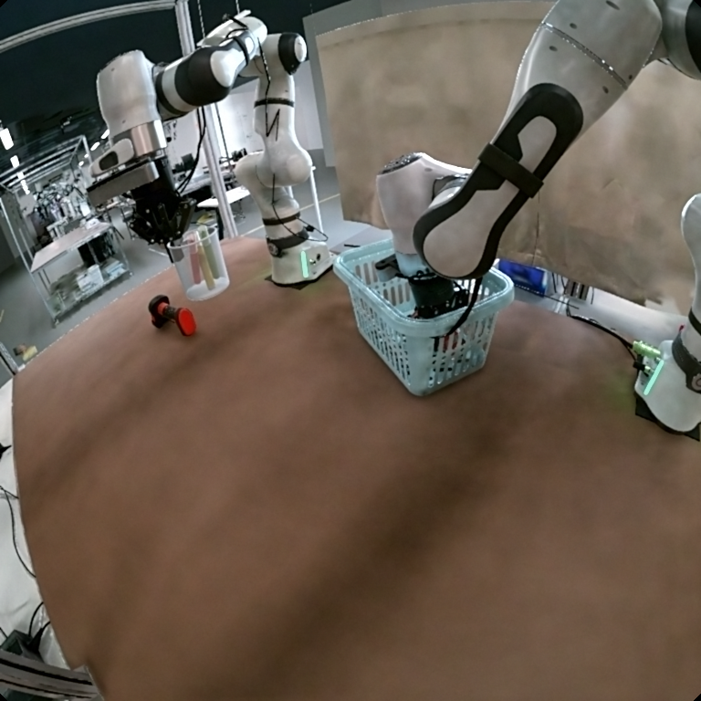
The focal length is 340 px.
What's the depth to the blue basket at pixel (402, 324)?
A) 0.462 m
B) 1.786 m
C) 0.908 m
A
Tell me which of the translucent plastic cup at pixel (202, 257) and point (250, 179) is more distant from the lens.
A) point (250, 179)
B) the translucent plastic cup at pixel (202, 257)
A
Let me know the depth of point (311, 617).
A) 0.324 m
B) 0.099 m
C) 0.055 m
D) 0.179 m
A
How far off is the translucent plastic cup at pixel (202, 257) from the blue basket at pixel (402, 324)?
A) 0.324 m
B) 0.174 m
A
Work out how much farther point (582, 403) lies from the camera than point (167, 164) does.
A) 0.104 m
B) 0.186 m
C) 0.058 m
A
